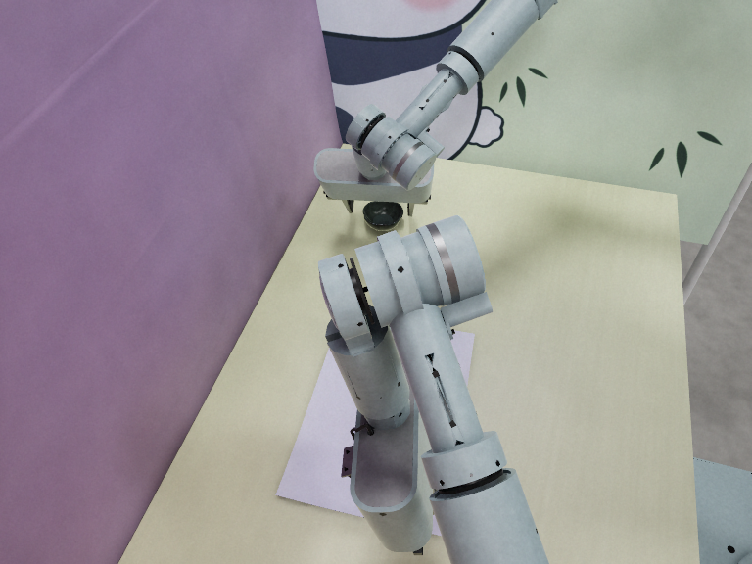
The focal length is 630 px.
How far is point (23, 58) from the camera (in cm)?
45.6
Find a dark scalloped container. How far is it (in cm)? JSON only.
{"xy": [381, 216], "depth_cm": 103.0}
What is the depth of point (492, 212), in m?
1.04
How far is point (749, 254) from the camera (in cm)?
200.6
